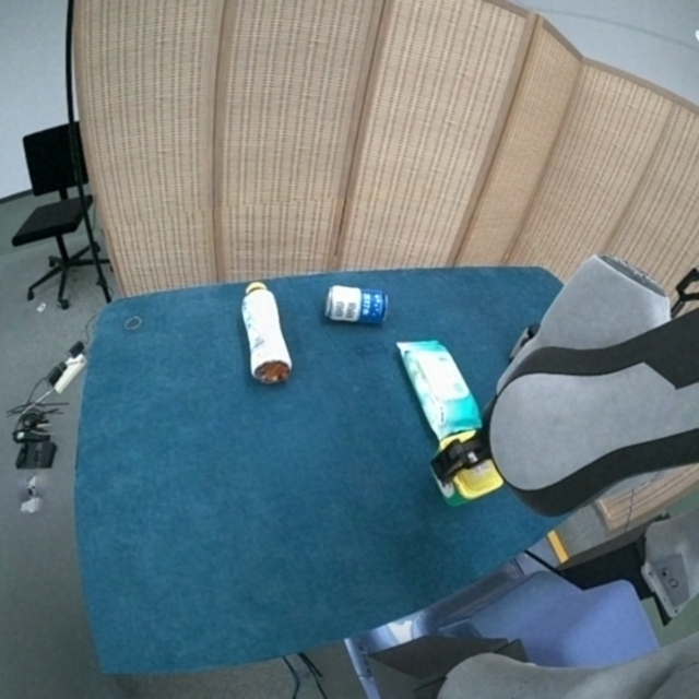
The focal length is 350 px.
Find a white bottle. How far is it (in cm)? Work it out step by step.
Position in the image: (256, 311)
Edge pixels: (249, 337), (280, 332)
Apparent size = √((280 − 249)² + (337 − 332)²) = 31 px
Actual size ≈ 5.5 cm
Distance from the camera = focal length × actual size ÷ apparent size = 350 × 5.5 ÷ 31 = 62.1 cm
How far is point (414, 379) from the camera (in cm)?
60.5
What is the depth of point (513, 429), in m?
0.168
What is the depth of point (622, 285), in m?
0.186
